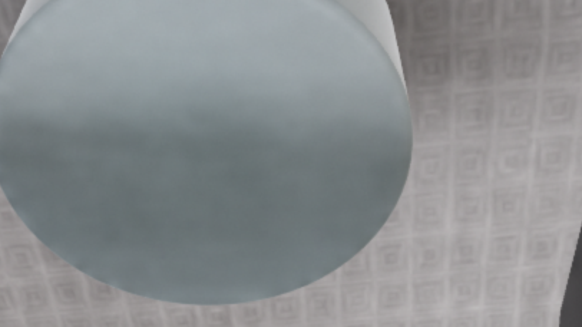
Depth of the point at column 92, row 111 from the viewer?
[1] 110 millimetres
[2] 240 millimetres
[1]
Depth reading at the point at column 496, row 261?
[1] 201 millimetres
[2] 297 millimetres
[1]
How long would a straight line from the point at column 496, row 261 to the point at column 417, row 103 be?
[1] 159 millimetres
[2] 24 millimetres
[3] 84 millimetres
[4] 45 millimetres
[4]
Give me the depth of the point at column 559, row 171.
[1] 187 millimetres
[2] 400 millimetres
[1]
